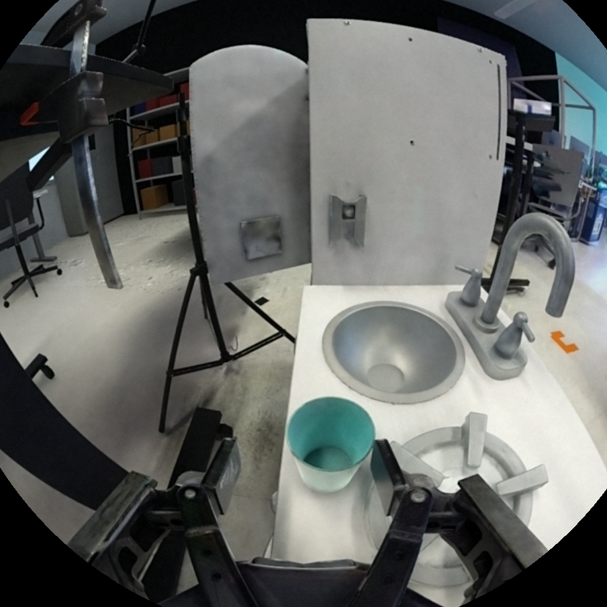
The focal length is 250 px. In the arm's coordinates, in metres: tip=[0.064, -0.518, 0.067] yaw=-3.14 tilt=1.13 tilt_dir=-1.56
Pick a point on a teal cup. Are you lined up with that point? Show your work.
Teal cup: pixel (332, 428)
Spot straight below the gripper: (307, 475)
Gap right in the image: about 0.017 m
Gap up in the image: about 0.026 m
Image right, in the arm's axes = (cos(yaw), sin(yaw)) = (cos(-3.14), sin(-3.14)) = (-1.000, -0.002)
Image up, in the arm's axes = (-sin(yaw), cos(yaw)) = (0.002, -1.000)
Move = gap right * image right + gap up * image up = 0.017 * (-1.000, -0.002) + 0.026 * (0.002, -1.000) = (-0.017, -0.026) m
Goal = tip + move = (0.064, -0.518) + (-0.017, -0.026) = (0.047, -0.544) m
Length of the move = sqrt((-0.017)^2 + (-0.026)^2) = 0.031 m
Lined up (within 0.02 m)? 0.031 >= 0.02, so no
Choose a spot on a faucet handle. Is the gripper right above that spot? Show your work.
Faucet handle: pixel (507, 340)
Spot straight below the gripper: (307, 475)
Gap right in the image: about 0.205 m
Gap up in the image: about 0.088 m
Image right, in the arm's axes = (cos(yaw), sin(yaw)) = (cos(-3.14), sin(-3.14)) = (-1.000, -0.002)
Image up, in the arm's axes = (-sin(yaw), cos(yaw)) = (0.002, -1.000)
Move = gap right * image right + gap up * image up = 0.205 * (-1.000, -0.002) + 0.088 * (0.002, -1.000) = (-0.205, -0.088) m
Goal = tip + move = (0.064, -0.518) + (-0.205, -0.088) = (-0.141, -0.606) m
Length of the move = sqrt((-0.205)^2 + (-0.088)^2) = 0.223 m
Lined up (within 0.02 m)? 0.223 >= 0.02, so no
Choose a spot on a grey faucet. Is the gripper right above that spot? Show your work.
Grey faucet: pixel (563, 268)
Spot straight below the gripper: (307, 475)
Gap right in the image: about 0.209 m
Gap up in the image: about 0.063 m
Image right, in the arm's axes = (cos(yaw), sin(yaw)) = (cos(-3.14), sin(-3.14)) = (-1.000, -0.002)
Image up, in the arm's axes = (-sin(yaw), cos(yaw)) = (0.002, -1.000)
Move = gap right * image right + gap up * image up = 0.209 * (-1.000, -0.002) + 0.063 * (0.002, -1.000) = (-0.209, -0.063) m
Goal = tip + move = (0.064, -0.518) + (-0.209, -0.063) = (-0.145, -0.581) m
Length of the move = sqrt((-0.209)^2 + (-0.063)^2) = 0.218 m
Lined up (within 0.02 m)? 0.218 >= 0.02, so no
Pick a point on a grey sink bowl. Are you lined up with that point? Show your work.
Grey sink bowl: pixel (419, 348)
Spot straight below the gripper: (307, 475)
Gap right in the image: about 0.145 m
Gap up in the image: about 0.168 m
Image right, in the arm's axes = (cos(yaw), sin(yaw)) = (cos(-3.14), sin(-3.14)) = (-1.000, -0.002)
Image up, in the arm's axes = (-sin(yaw), cos(yaw)) = (0.002, -1.000)
Move = gap right * image right + gap up * image up = 0.145 * (-1.000, -0.002) + 0.168 * (0.002, -1.000) = (-0.145, -0.168) m
Goal = tip + move = (0.064, -0.518) + (-0.145, -0.168) = (-0.081, -0.686) m
Length of the move = sqrt((-0.145)^2 + (-0.168)^2) = 0.222 m
Lined up (within 0.02 m)? 0.222 >= 0.02, so no
